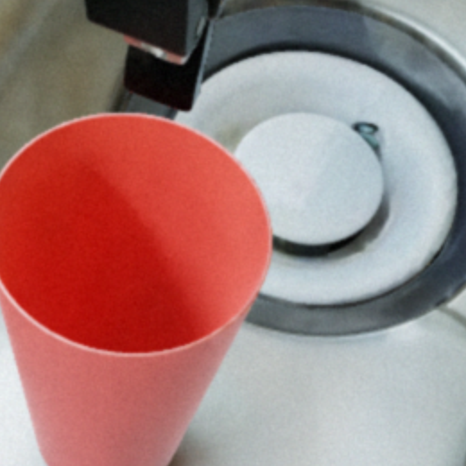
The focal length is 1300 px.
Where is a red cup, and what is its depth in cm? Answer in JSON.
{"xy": [160, 293], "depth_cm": 49.3}
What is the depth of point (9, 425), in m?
0.532
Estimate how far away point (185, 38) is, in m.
0.304
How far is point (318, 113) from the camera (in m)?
0.653
